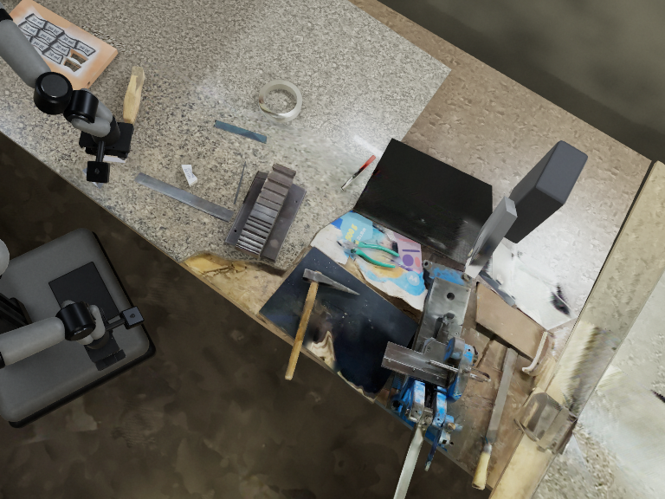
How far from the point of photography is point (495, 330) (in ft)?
5.01

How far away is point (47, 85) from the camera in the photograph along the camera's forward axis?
122.3cm

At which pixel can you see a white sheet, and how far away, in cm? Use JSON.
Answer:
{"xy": [529, 291], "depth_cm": 157.5}

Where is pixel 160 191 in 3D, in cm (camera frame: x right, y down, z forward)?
(-39.3, -13.4, 152.5)

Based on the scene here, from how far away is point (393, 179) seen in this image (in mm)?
1606

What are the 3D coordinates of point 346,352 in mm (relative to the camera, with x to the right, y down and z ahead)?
(31, 224, 1458)

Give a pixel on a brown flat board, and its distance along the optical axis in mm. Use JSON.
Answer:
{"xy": [490, 305], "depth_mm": 1545}

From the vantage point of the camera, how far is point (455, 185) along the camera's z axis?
5.330ft

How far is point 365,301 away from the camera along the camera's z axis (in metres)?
1.50

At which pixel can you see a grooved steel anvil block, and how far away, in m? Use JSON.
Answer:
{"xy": [261, 233], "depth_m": 1.455}

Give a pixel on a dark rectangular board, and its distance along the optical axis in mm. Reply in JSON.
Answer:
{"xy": [353, 326], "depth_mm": 1478}

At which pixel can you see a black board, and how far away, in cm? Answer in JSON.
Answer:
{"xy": [416, 205], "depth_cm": 159.4}

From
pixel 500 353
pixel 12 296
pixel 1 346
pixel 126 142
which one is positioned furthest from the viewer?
pixel 12 296

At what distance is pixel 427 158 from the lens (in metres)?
1.64

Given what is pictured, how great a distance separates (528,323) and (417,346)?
284 millimetres

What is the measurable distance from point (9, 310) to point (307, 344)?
3.069ft

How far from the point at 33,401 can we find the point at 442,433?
1298mm

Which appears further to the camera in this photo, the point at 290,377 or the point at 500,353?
the point at 500,353

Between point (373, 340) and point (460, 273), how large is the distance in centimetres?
26.6

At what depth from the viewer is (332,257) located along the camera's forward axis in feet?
5.06

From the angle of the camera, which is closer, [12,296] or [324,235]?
[324,235]

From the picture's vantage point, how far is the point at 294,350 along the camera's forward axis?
1429 mm
